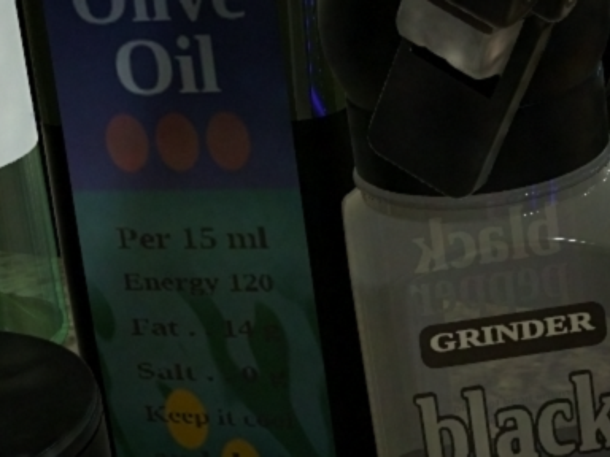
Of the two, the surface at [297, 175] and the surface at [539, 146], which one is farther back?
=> the surface at [297, 175]
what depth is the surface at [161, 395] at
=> 43.4 cm
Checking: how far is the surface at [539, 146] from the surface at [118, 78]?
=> 11.6 cm
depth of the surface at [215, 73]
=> 40.0 cm
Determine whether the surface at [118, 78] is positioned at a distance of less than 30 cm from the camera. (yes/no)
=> no
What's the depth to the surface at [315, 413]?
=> 42.2 cm
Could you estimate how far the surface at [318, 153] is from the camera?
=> 40.2 cm
